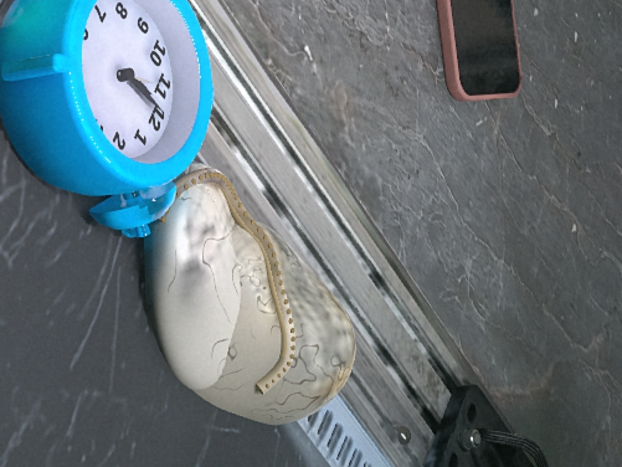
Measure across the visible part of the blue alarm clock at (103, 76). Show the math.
True span ≈ 11.1 cm
Edge pixels: (11, 5), (198, 150)
Span in pixels = √((198 - 11)² + (150 - 5)²) = 237 px
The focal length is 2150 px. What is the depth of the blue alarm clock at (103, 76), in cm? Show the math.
Depth = focal length · true span / span in pixels = 2150 · 11.1 / 237 = 100.7 cm
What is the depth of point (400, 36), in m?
1.236
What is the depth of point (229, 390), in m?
1.053
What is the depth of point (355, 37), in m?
1.201
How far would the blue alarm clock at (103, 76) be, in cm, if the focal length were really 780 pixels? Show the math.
Depth = focal length · true span / span in pixels = 780 · 11.1 / 237 = 36.5 cm
